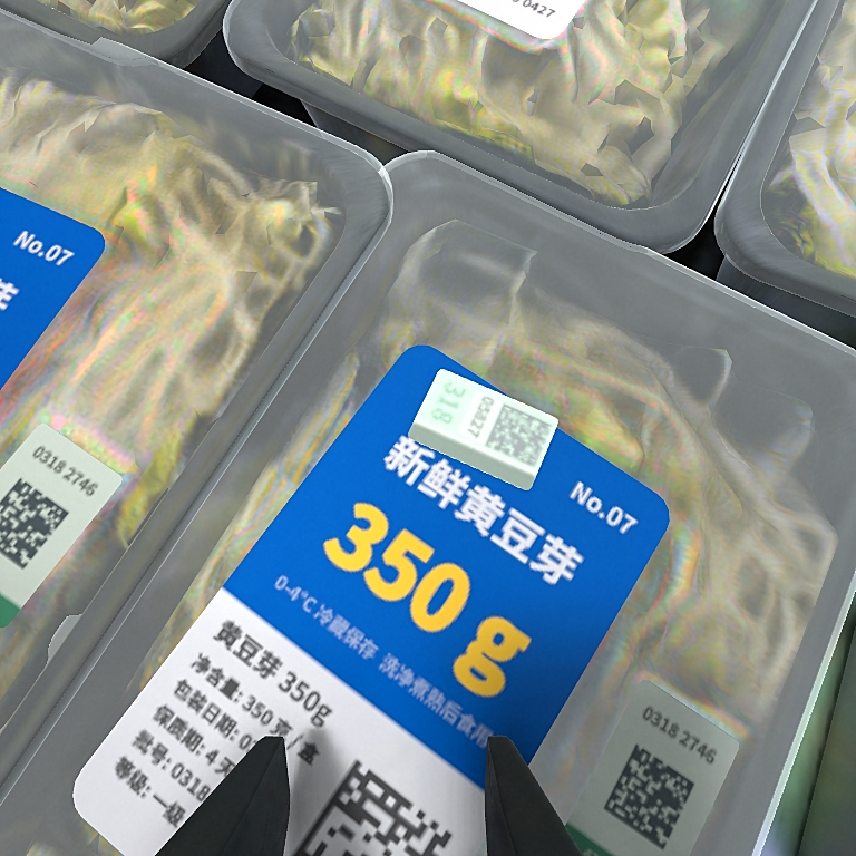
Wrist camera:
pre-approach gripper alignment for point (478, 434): right by 0.016 m, up by 0.037 m
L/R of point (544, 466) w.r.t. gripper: right
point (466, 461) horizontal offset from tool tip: right by 0.013 m
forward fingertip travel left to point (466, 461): 0.038 m
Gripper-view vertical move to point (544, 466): up
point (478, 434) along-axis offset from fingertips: 0.041 m
